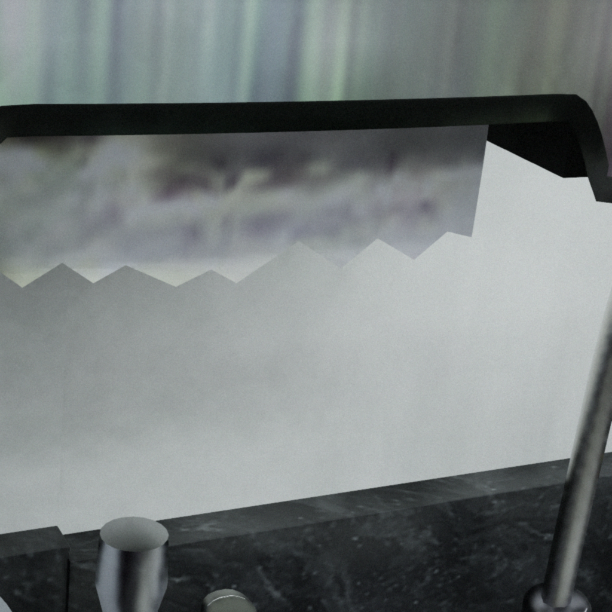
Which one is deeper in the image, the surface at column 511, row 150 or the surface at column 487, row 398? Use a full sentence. Of the surface at column 487, row 398 and the surface at column 511, row 150, the more distant from the viewpoint is the surface at column 487, row 398.
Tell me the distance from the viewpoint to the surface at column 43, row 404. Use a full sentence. The range from the camera to the surface at column 43, row 404 is 27.9 inches.
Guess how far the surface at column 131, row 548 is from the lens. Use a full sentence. Relative to the camera, the surface at column 131, row 548 sits at a depth of 25.2 inches.
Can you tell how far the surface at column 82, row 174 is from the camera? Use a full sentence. The estimated depth of the surface at column 82, row 174 from the camera is 20.3 inches.
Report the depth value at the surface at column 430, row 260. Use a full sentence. Judging by eye, the surface at column 430, row 260 is 30.4 inches from the camera.
